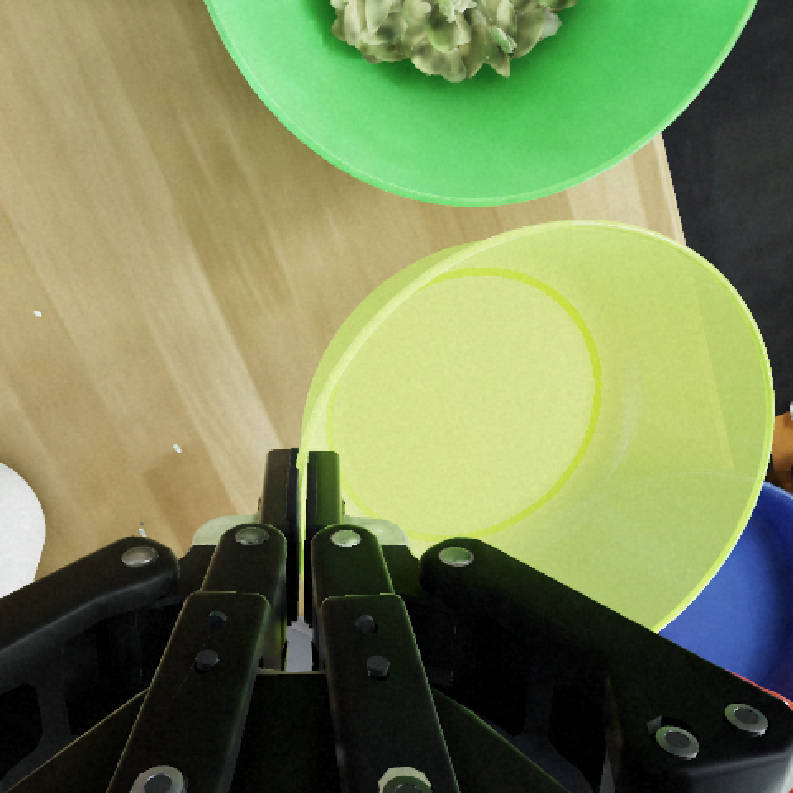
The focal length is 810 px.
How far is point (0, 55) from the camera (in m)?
0.259
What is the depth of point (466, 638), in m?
0.133
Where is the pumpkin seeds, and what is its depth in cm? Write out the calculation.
Pixel: (433, 55)
Endpoints: (419, 41), (538, 41)
Apparent size = 538 - 419 = 119 px
Real size ≈ 3.9 cm
Depth = focal length * real size / apparent size = 810 * 3.9 / 119 = 26.5 cm
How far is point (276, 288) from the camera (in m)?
0.296
